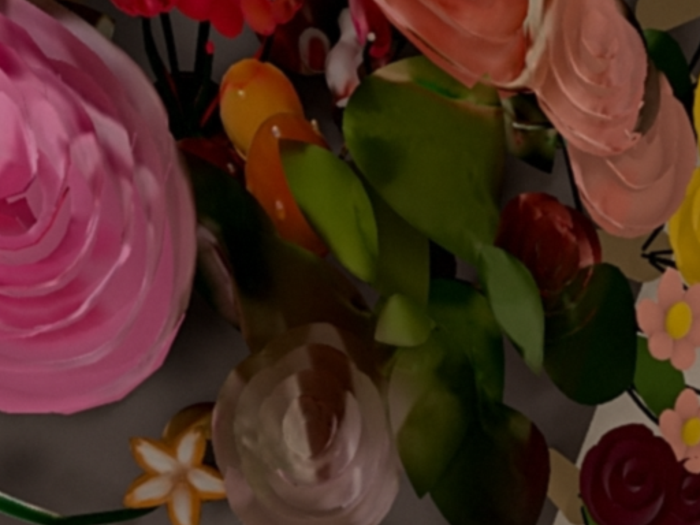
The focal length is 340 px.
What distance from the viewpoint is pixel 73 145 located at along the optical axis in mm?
109

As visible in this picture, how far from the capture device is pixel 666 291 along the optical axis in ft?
0.559

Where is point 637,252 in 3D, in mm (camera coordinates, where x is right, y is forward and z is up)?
(252, 298, 8)

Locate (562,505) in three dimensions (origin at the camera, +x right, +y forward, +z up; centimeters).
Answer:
(20.7, 32.5, -23.7)

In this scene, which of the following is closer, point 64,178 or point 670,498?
point 64,178

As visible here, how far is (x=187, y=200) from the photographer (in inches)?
4.77

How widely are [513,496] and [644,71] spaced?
23.3 cm

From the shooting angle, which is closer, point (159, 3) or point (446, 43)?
point (446, 43)

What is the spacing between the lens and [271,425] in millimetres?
167

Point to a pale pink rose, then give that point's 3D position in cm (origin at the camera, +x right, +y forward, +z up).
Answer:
(302, 432), at (-2.4, 17.4, -8.8)

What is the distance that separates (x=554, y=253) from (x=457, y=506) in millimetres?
156

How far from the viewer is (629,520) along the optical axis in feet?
0.666

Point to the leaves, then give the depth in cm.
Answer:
[428,402], 17.2 cm

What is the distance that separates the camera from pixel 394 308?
0.152 meters

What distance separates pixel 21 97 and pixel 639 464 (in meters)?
0.314

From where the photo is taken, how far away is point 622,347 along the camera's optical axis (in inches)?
8.32

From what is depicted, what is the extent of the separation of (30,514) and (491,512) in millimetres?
301

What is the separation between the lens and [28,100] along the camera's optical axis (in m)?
0.101

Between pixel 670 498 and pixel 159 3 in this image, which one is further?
pixel 670 498
